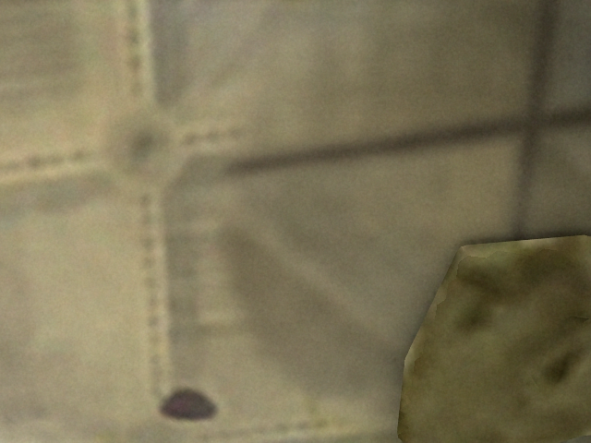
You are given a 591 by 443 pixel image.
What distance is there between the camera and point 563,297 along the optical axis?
0.138 metres

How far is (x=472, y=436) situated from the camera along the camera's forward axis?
15.3 centimetres

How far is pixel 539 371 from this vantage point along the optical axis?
5.74 inches

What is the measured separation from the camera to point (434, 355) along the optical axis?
14.5cm

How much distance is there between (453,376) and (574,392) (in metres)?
0.025

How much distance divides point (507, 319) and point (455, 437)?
0.029 m

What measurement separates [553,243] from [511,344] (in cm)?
2.1

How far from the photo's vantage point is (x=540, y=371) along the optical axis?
14.6cm

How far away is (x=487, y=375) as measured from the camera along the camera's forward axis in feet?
0.478

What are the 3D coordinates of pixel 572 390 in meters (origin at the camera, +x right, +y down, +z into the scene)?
(0.055, 0.034, 0.147)

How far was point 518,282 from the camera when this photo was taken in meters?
0.138

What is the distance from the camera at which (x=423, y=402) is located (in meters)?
0.150

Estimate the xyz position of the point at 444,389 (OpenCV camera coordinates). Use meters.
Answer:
(0.030, 0.034, 0.147)

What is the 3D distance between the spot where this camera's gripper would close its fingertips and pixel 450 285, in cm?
6.8

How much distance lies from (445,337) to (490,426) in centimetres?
2.5

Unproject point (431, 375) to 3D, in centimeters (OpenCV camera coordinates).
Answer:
(2.7, 3.1, 14.7)

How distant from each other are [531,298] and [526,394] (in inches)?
0.85

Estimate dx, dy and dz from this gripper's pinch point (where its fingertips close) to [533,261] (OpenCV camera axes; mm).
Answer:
(44, 7, 56)

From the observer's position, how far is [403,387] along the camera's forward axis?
152 millimetres
